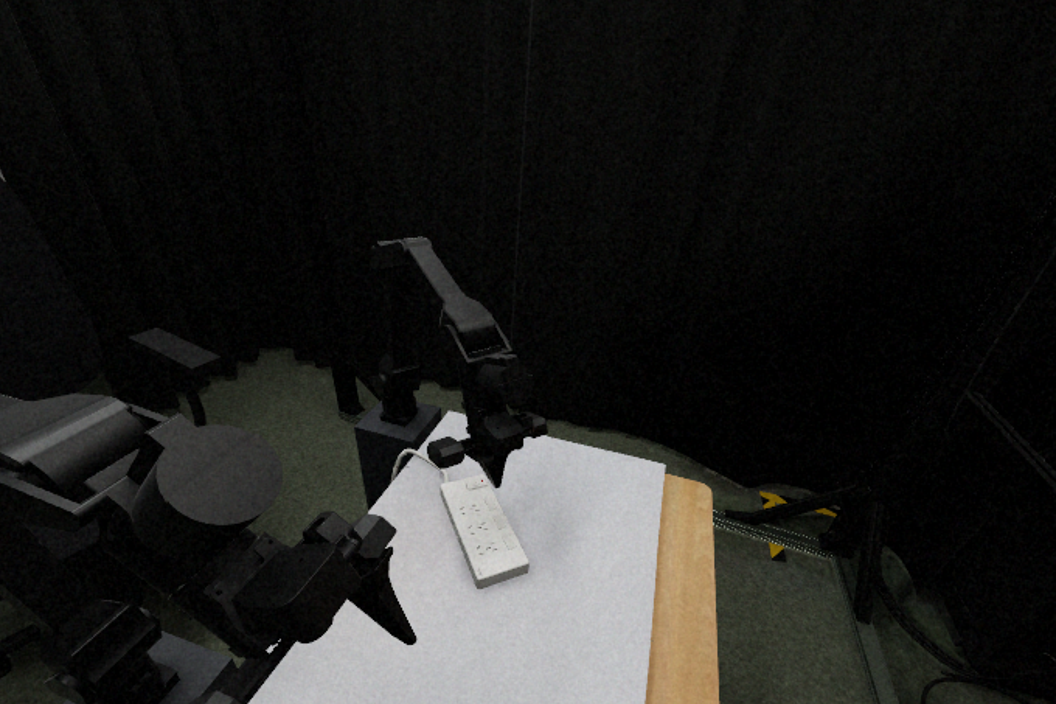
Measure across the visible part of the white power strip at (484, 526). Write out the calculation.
Actual size ≈ 9.3 cm
Opposite edges: (456, 538), (507, 518)
Apparent size = √((507 − 456)² + (538 − 518)²) = 55 px
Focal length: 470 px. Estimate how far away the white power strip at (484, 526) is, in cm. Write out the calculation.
Distance = focal length × actual size / apparent size = 470 × 9.3 / 55 = 79.5 cm
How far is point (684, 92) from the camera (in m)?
1.436
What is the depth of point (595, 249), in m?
1.722
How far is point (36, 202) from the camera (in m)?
1.490
